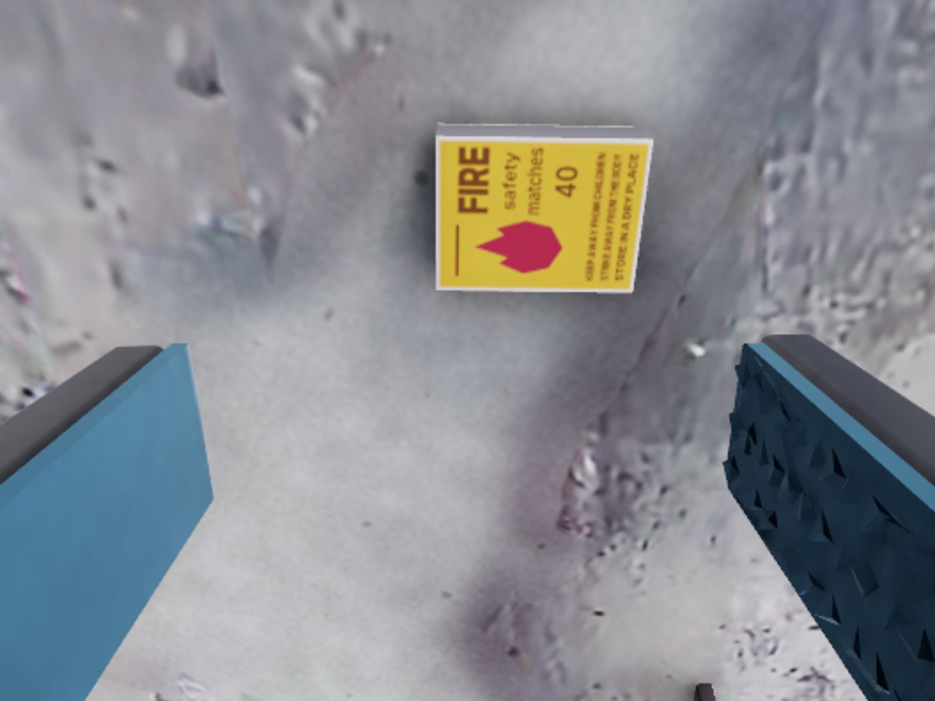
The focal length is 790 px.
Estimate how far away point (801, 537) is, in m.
0.074
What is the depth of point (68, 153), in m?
0.191
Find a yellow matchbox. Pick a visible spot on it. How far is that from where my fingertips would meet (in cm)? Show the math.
Where the fingertips would meet: at (462, 419), depth ≈ 9.4 cm
Yellow matchbox: at (528, 179), depth ≈ 17.9 cm
Ahead = object depth - fingertip depth = 17.9 - 9.4 = 8.5 cm
Right of the fingertips ≈ 1.5 cm
Down from the fingertips ≈ -5.5 cm
Straight-line distance = sqrt(ahead^2 + right^2 + down^2) = sqrt(8.5^2 + 1.5^2 + (-5.5)^2) = 10.2 cm
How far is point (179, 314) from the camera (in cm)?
21.3
